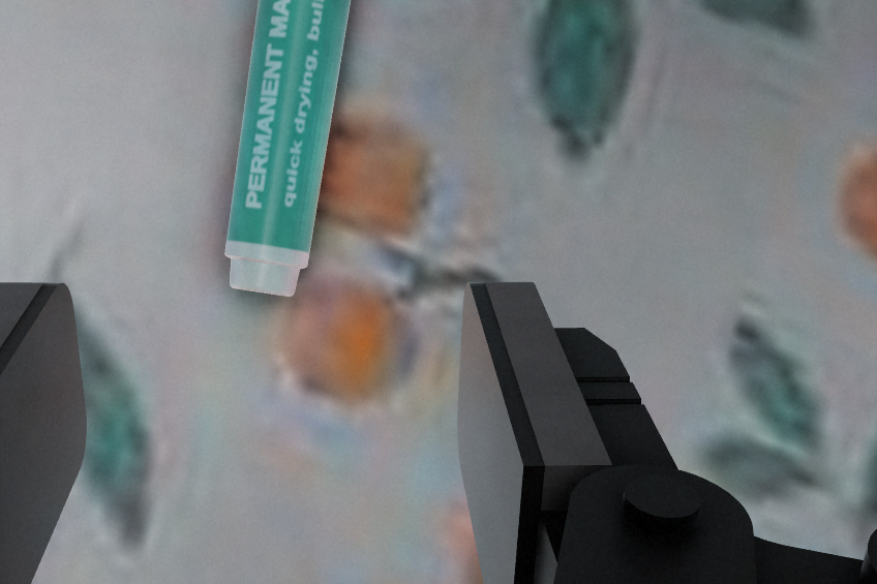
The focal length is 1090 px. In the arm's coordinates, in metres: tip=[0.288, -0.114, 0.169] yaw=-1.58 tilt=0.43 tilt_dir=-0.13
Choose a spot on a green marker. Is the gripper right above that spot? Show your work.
Green marker: pixel (281, 99)
Where the gripper would land: (276, 346)
Error right in the image ≈ 0.002 m
Error up in the image ≈ 0.042 m
Image right, in the arm's axes = (cos(yaw), sin(yaw)) = (cos(-1.58), sin(-1.58)) = (-0.009, -1.000)
Image up, in the arm's axes = (-sin(yaw), cos(yaw)) = (1.000, -0.009)
Move = error right * image right + error up * image up = 0.002 * (-0.009, -1.000) + 0.042 * (1.000, -0.009) = (0.042, -0.002) m
Goal = tip + move = (0.288, -0.114) + (0.042, -0.002) = (0.330, -0.116) m
Length of the move = sqrt(0.042^2 + (-0.002)^2) = 0.042 m
Lined up (within 0.02 m)? 0.042 >= 0.02, so no
